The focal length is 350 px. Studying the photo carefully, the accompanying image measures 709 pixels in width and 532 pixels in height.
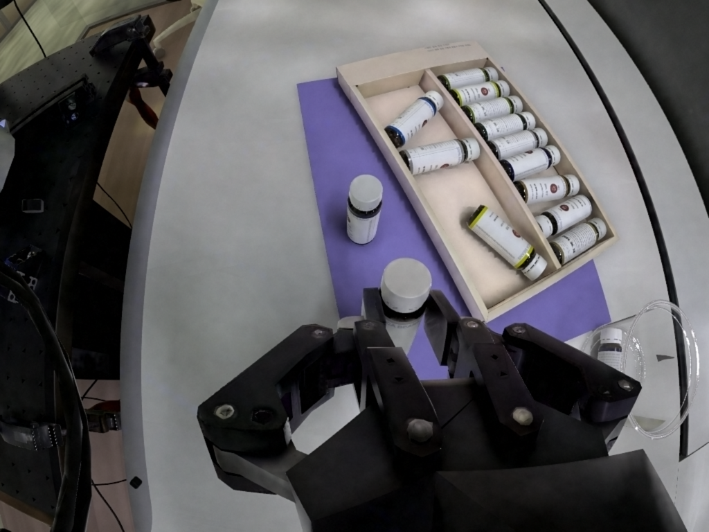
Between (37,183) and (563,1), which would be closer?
(37,183)

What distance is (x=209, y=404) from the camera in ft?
0.256

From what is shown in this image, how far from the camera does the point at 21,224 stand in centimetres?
25.9

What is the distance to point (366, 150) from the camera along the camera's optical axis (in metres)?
0.320

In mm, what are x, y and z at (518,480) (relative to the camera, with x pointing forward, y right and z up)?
(38, 23, -30)

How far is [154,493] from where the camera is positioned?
223mm

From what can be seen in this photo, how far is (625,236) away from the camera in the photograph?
1.001ft

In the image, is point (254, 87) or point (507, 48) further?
point (507, 48)

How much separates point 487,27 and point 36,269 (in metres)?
0.633

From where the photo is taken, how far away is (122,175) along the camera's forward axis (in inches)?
44.20

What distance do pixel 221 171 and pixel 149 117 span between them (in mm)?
329

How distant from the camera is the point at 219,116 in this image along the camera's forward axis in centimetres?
33.3

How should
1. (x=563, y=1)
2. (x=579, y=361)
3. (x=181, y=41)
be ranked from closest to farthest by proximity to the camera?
(x=579, y=361)
(x=563, y=1)
(x=181, y=41)

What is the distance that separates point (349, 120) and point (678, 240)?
438mm

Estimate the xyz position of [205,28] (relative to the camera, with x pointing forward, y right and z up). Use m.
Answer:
(0.385, -0.214, 0.341)

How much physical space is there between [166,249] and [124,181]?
1.138 meters

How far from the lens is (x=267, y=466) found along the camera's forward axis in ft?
0.233
